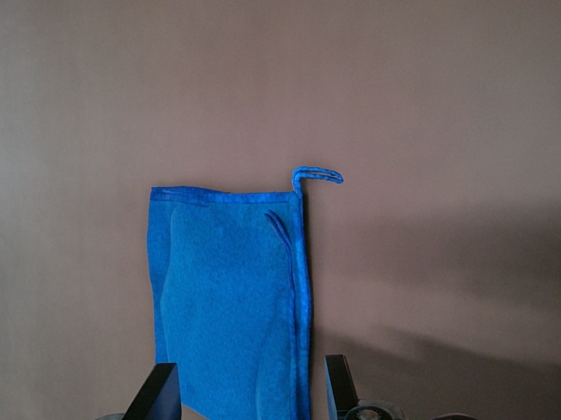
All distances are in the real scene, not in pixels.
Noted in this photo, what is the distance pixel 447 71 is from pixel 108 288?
12.87 inches

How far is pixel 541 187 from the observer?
16.7 cm

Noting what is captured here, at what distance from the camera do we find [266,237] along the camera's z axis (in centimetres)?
24.8

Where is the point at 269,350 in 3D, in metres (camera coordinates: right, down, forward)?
(-0.006, 0.081, 0.250)

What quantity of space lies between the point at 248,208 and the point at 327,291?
0.218ft

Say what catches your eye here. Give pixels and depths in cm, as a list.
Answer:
- blue towel (259, 366): 25.8 cm

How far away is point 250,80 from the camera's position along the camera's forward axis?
262mm

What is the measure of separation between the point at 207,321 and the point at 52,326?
0.278m

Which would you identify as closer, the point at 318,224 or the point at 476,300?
the point at 476,300

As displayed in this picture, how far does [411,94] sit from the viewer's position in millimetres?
198

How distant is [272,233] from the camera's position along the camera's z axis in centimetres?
24.6

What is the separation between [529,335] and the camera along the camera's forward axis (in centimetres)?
17.2

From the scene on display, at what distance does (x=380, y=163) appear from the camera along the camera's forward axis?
20.9 cm

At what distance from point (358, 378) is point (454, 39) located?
0.546ft

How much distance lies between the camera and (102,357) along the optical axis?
15.85 inches

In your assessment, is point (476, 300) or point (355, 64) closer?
point (476, 300)

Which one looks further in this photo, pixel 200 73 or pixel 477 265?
pixel 200 73

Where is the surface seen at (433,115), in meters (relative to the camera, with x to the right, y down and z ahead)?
(0.067, -0.041, 0.192)
